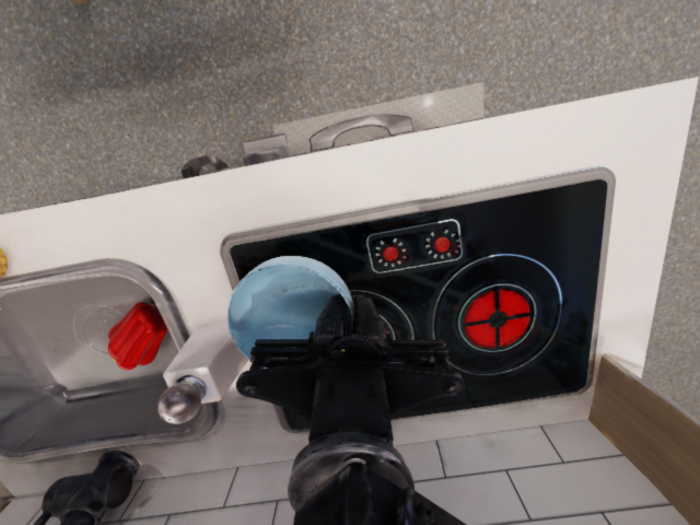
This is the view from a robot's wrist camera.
Is the red bell pepper located at (142, 341) or is the spot at pixel (163, 23) the farther one from the camera?
spot at pixel (163, 23)

How far back from the lens is the black faucet located at (54, 489)? In m, please. Round it.
0.28

Where along the depth axis is the spot at pixel (60, 117), counting from the camera? In m, please. Round it.
0.71

Is it the spot at pixel (139, 234) or the spot at pixel (278, 479) that's farther from the camera?
spot at pixel (278, 479)

